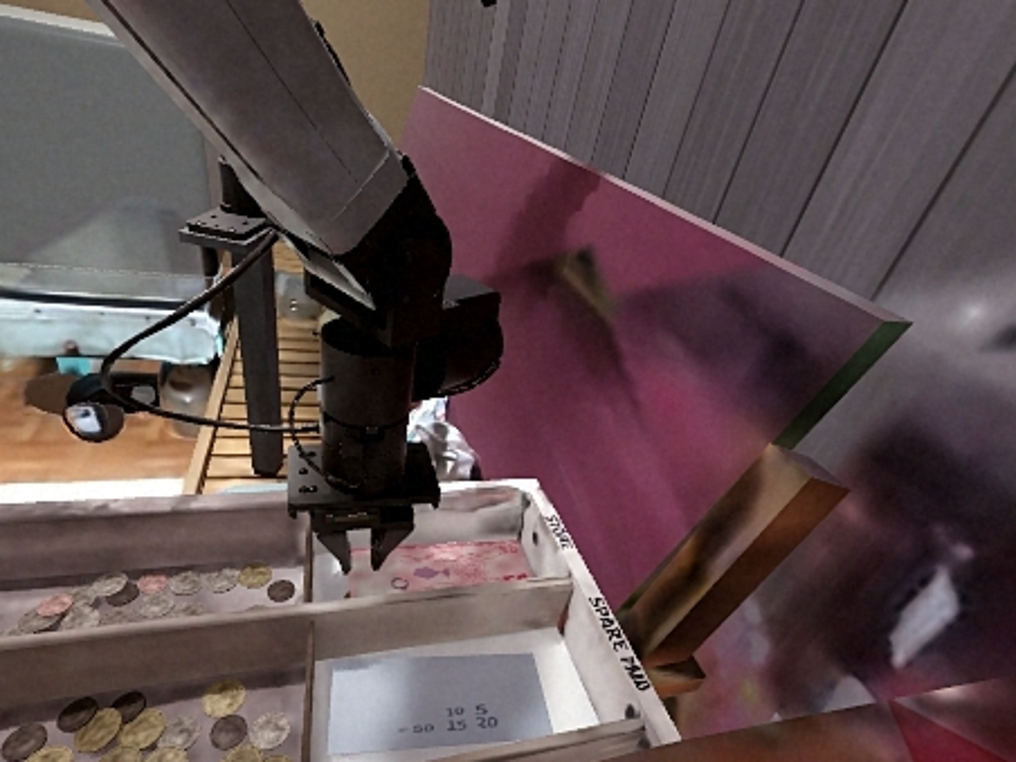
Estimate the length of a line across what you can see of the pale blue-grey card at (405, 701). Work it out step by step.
True size ≈ 14.7 cm
Edges: (330, 708), (543, 691)
Apparent size = sqrt((543 - 330)^2 + (708 - 691)^2) = 214 px
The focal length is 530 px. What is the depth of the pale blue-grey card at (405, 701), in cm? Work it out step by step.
Distance = focal length * true size / apparent size = 530 * 14.7 / 214 = 36.4 cm
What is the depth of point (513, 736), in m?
0.356
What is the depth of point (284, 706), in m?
0.349
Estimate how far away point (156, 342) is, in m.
1.439
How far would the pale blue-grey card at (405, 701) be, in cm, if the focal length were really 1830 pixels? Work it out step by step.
Distance = focal length * true size / apparent size = 1830 * 14.7 / 214 = 125.7 cm
